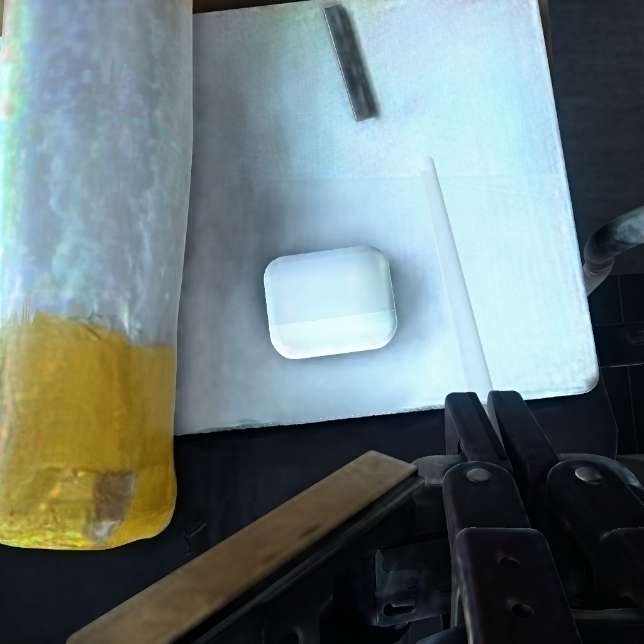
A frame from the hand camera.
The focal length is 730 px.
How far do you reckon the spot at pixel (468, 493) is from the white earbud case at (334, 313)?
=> It's about 0.187 m.
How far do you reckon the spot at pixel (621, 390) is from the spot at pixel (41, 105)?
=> It's about 0.836 m.
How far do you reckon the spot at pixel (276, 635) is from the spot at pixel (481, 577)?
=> It's about 0.028 m.
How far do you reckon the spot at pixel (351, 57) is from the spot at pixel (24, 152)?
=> It's about 0.154 m.
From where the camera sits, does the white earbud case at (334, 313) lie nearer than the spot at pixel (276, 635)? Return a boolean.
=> false
